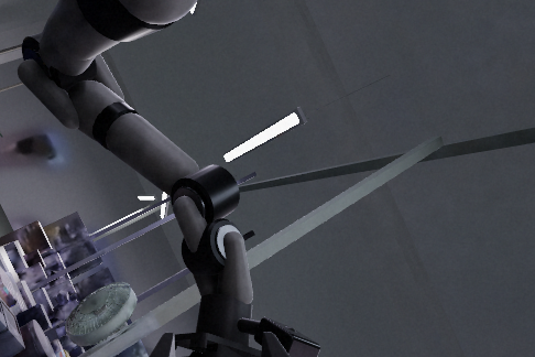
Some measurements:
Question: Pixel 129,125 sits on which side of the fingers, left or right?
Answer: Left.

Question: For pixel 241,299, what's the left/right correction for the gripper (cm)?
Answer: Right 2.9 cm.

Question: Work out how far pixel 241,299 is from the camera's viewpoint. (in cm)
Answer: 41.5 cm.

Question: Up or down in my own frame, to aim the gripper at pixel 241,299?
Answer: Down.

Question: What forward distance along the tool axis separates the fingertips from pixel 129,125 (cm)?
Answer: 38.2 cm.

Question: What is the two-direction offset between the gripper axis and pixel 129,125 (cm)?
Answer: Left 10.4 cm, then down 4.9 cm.

